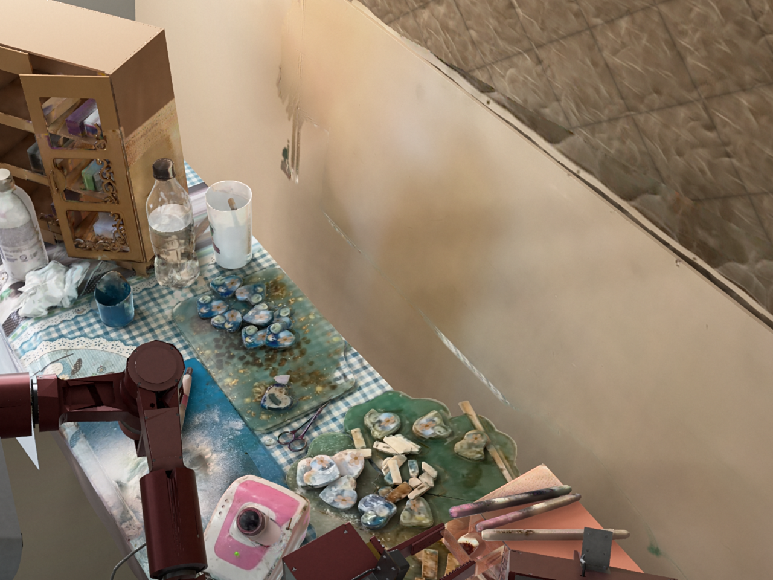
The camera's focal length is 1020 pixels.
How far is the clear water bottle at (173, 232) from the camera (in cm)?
159.7
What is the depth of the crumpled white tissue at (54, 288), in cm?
166.0
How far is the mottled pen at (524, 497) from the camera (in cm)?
114.1
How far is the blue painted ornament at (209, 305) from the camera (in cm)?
165.3
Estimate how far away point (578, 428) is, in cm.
153.7
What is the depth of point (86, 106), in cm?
156.4
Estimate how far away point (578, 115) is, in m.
1.364
